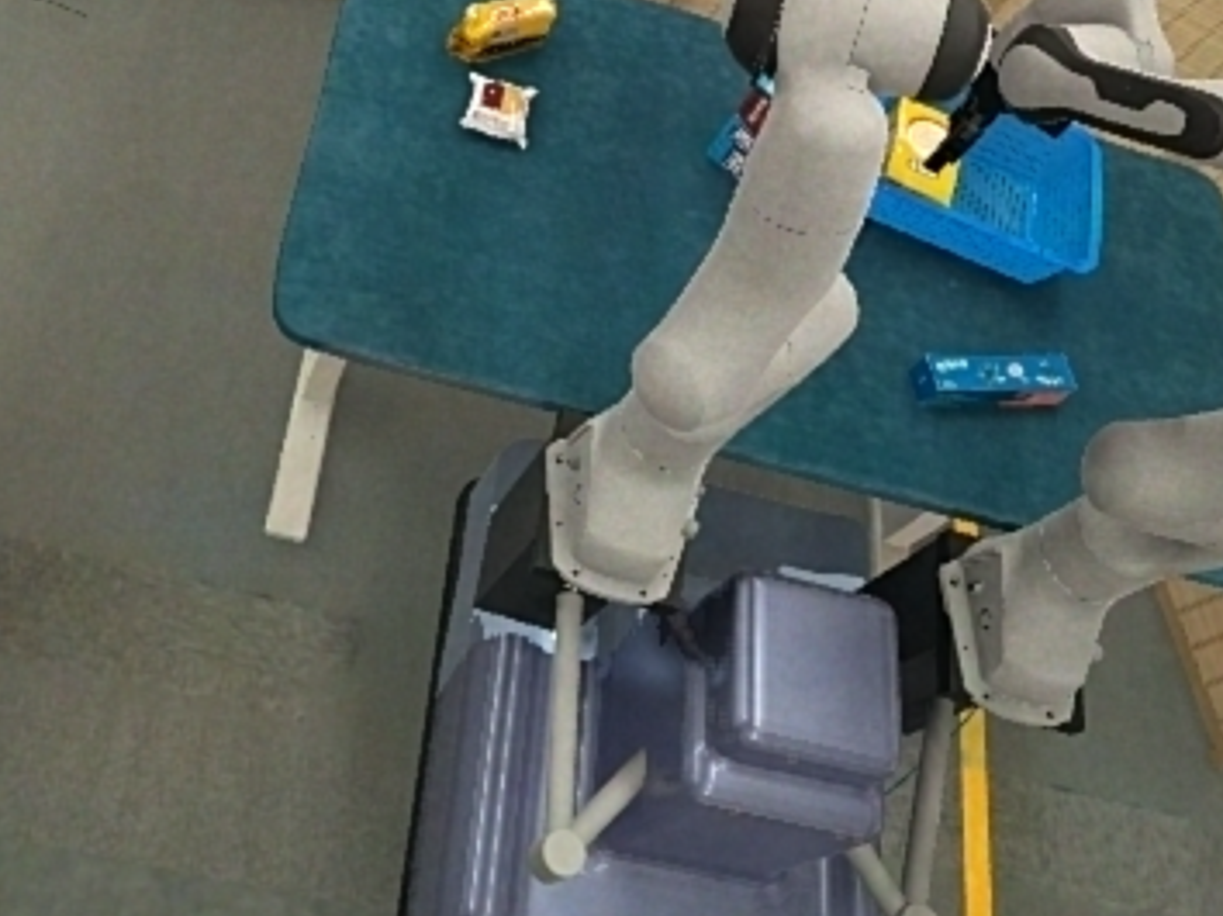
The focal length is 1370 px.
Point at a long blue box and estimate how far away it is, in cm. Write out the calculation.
Location: (1020, 375)
Opposite edges: (909, 378), (1074, 378)
Apparent span = 1074 - 909 = 165 px
True span ≈ 22.6 cm
Distance from the camera = focal length · true span / apparent span = 1370 · 22.6 / 165 = 187.6 cm
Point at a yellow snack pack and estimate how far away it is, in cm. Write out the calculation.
Location: (530, 29)
Opposite edges: (449, 39), (555, 16)
Apparent span = √((555 - 449)² + (39 - 16)²) = 108 px
True span ≈ 15.0 cm
Distance from the camera = focal length · true span / apparent span = 1370 · 15.0 / 108 = 190.3 cm
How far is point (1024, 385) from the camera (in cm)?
178.7
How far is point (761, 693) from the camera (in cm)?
149.0
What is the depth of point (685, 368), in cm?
123.5
